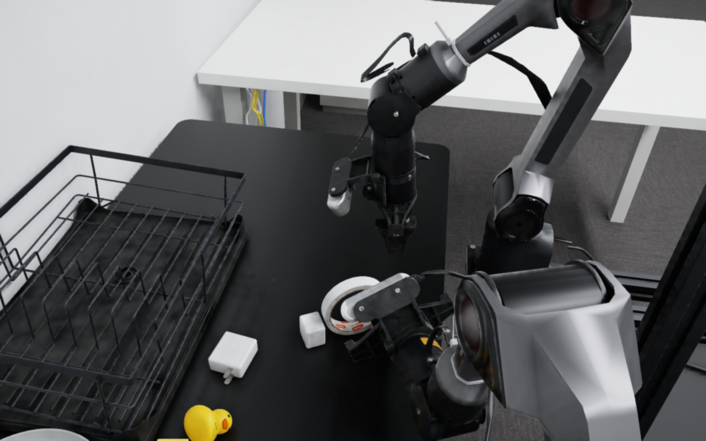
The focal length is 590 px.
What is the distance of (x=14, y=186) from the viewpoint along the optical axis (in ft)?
2.78

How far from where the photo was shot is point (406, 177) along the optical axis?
2.582 feet

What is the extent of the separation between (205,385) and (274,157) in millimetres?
554

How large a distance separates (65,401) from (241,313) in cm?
24.9

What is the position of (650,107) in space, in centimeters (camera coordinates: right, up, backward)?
(68.9, 26.1, -137.3)

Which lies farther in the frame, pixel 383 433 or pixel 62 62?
pixel 62 62

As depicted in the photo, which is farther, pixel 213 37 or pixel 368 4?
pixel 368 4

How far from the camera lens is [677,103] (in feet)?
4.57

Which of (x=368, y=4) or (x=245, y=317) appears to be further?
(x=368, y=4)

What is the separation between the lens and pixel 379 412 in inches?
28.92

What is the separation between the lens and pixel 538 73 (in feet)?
4.96

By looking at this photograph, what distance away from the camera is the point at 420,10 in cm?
187.9

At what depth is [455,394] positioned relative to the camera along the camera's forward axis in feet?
1.69

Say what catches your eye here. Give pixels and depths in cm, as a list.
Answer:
- white cube (317, 334): 79.7 cm
- black dish rack (33, 182): 86.9 cm
- yellow rubber duck (199, 424): 67.8 cm
- white charger (232, 350): 77.6 cm

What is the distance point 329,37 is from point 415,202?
2.572ft

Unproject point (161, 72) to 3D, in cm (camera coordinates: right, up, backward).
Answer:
(-41.7, 32.2, -128.8)

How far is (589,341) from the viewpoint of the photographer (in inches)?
13.39

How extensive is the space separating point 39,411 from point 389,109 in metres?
0.55
